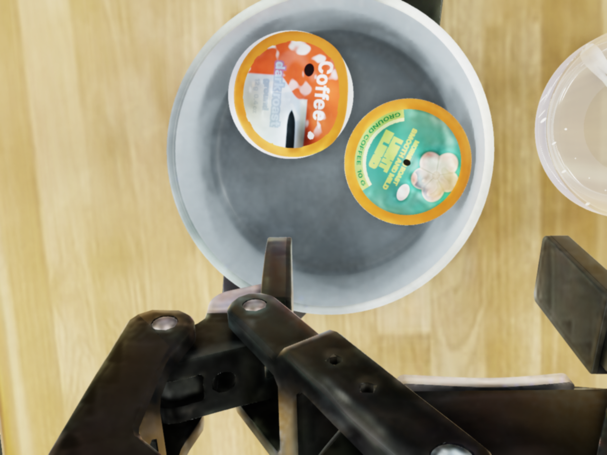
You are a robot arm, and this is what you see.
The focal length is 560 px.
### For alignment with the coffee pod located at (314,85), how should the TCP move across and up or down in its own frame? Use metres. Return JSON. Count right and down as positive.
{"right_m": -0.029, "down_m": -0.043}

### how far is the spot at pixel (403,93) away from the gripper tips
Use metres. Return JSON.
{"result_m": 0.116}

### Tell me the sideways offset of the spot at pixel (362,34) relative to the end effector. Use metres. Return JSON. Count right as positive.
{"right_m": -0.007}

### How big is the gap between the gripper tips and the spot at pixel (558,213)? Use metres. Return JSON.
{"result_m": 0.131}

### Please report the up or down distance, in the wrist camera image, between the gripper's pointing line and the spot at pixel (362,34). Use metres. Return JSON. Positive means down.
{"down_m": -0.059}

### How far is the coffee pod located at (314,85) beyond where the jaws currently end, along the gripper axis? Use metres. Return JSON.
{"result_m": 0.071}

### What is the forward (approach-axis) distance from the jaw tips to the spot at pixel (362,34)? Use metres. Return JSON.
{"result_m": 0.114}

